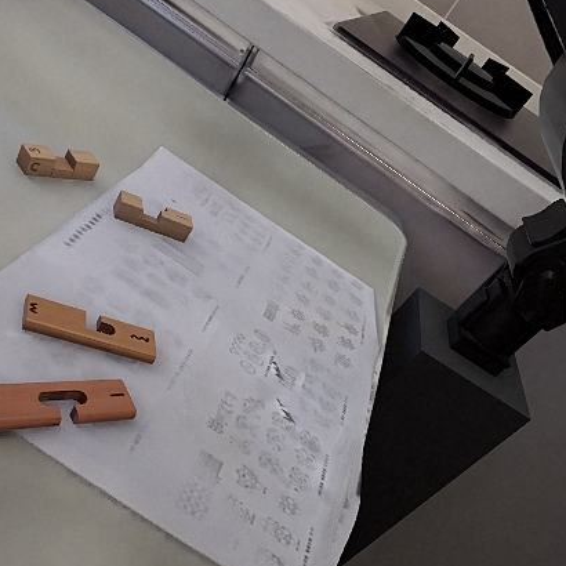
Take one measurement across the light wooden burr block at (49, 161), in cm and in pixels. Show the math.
Physical size: about 7.0 cm
Endpoints: (16, 157), (99, 168)
Apparent size = sqrt((99 - 16)^2 + (168 - 157)^2) = 84 px
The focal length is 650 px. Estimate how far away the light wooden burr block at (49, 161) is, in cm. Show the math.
Depth = focal length * physical size / apparent size = 650 * 7.0 / 84 = 54.2 cm
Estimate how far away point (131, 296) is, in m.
0.48
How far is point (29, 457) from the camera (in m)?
0.35
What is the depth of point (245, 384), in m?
0.48
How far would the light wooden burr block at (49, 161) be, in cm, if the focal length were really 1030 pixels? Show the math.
Depth = focal length * physical size / apparent size = 1030 * 7.0 / 84 = 85.8 cm
